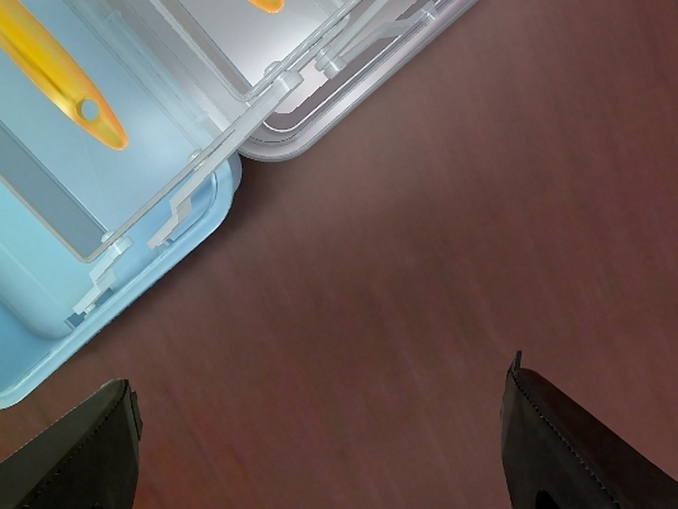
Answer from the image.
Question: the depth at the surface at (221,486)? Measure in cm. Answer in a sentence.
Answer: It's roughly 32.3 cm from the lens.

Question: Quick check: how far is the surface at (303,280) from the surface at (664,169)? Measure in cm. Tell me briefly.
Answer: 17.7 cm

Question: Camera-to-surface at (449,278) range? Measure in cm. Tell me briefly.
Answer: Estimated at 29.5 cm.

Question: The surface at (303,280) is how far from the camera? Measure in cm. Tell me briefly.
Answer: Somewhere near 29.7 cm.

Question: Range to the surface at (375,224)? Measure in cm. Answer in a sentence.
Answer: It's 29.0 cm away.

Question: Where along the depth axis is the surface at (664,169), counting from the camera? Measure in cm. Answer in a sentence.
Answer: It's roughly 28.2 cm from the lens.

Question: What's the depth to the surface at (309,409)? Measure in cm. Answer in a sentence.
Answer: I'd say 31.2 cm.

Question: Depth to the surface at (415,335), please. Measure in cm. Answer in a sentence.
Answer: Its depth is about 30.2 cm.

